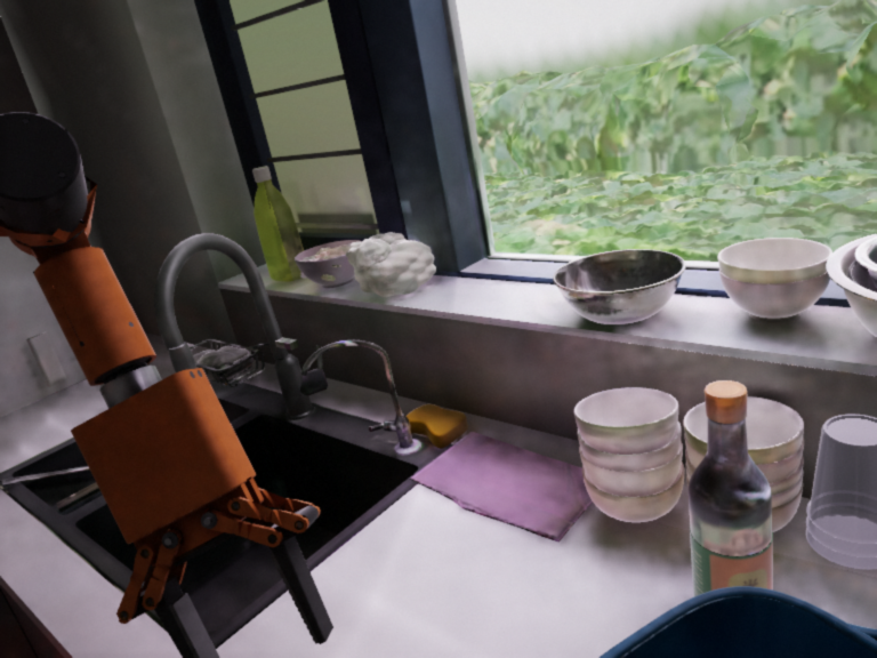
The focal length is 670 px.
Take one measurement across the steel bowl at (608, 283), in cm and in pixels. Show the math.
Actual size ~ 14.5 cm
Opposite edges: (560, 292), (679, 281)
Size in the image = sqrt((679 - 560)**2 + (292 - 281)**2) = 120 px
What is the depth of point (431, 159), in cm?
110.4
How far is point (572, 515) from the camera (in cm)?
79.4
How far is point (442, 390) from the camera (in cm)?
109.8
